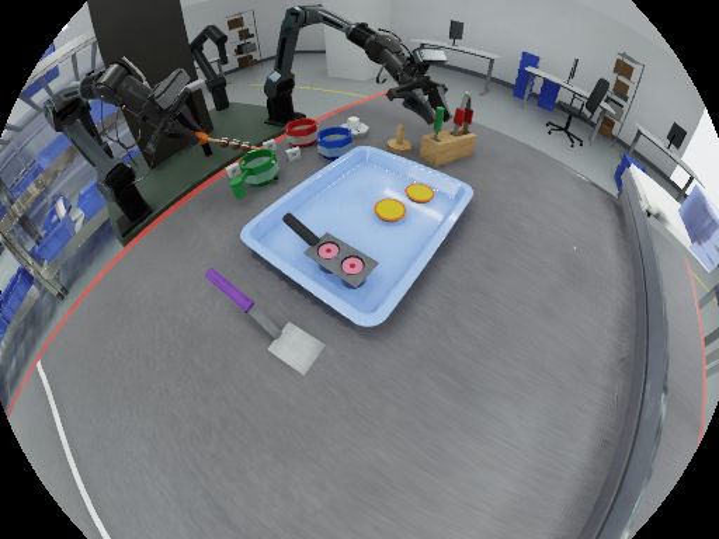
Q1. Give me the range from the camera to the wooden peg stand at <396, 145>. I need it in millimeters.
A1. 568 mm

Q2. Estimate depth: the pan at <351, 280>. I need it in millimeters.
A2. 326 mm

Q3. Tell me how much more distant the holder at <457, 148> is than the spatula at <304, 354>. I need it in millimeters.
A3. 223 mm

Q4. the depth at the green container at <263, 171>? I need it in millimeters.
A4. 471 mm

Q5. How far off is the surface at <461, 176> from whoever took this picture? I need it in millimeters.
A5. 514 mm

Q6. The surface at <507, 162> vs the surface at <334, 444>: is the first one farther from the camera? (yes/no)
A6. yes

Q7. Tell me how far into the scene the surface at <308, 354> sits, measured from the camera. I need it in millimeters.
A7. 301 mm

